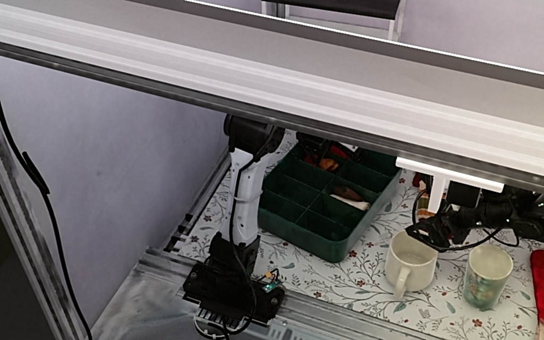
please estimate depth for the point at x=489, y=13 Answer: 5.6 ft
For the point at x=472, y=195 and the point at x=448, y=325, which is farther from the camera? Answer: the point at x=448, y=325
Camera-to-point at x=442, y=39 range? Answer: 5.9 ft
distance from camera to the point at x=533, y=53? Answer: 5.7 ft
